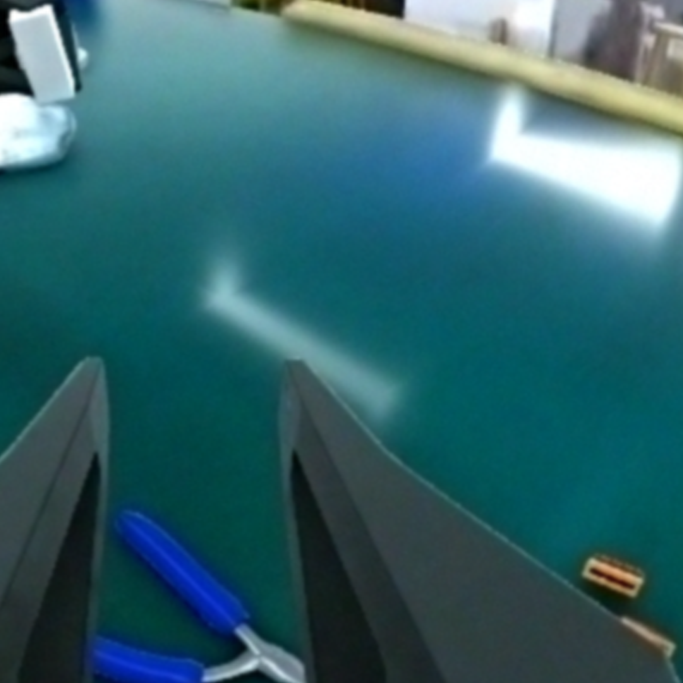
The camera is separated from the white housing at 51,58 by 26.7 centimetres.
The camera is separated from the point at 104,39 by 134.4 centimetres.
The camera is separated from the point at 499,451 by 47.4 centimetres.
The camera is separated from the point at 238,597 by 36.1 centimetres.
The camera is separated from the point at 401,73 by 126.3 centimetres.
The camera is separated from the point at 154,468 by 42.7 centimetres.
